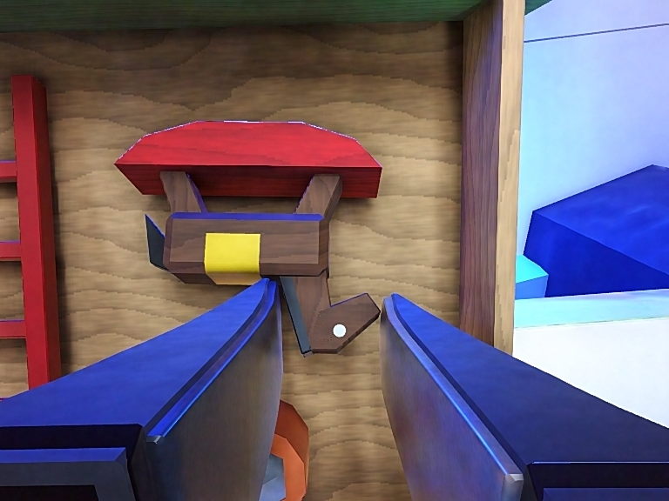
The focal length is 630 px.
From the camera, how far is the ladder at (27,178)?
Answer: Estimated at 0.144 m.
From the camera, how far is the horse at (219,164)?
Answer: Estimated at 0.130 m.
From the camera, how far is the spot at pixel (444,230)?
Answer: Estimated at 0.155 m.
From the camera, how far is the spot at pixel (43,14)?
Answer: Estimated at 0.124 m.
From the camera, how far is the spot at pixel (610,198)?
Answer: Estimated at 0.812 m.
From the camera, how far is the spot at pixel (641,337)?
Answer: Estimated at 0.170 m.
